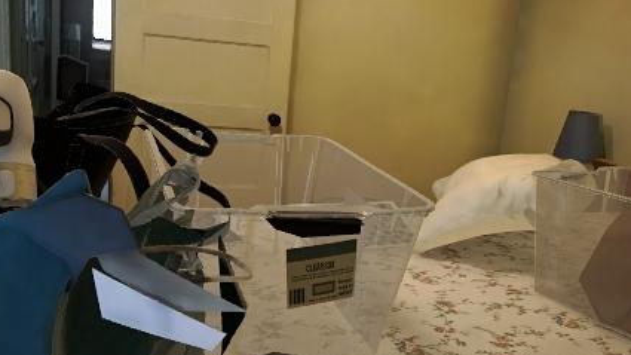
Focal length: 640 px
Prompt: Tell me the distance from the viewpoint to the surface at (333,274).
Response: 0.949 m

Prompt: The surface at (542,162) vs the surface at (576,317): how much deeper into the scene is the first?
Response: 0.362 m

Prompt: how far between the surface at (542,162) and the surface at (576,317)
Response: 0.484 m

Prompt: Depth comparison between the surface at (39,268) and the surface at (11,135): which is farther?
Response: The surface at (11,135)

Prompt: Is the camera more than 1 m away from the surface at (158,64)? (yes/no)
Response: Yes

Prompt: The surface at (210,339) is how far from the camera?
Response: 0.423 m

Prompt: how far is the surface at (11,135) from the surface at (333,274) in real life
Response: 0.461 m

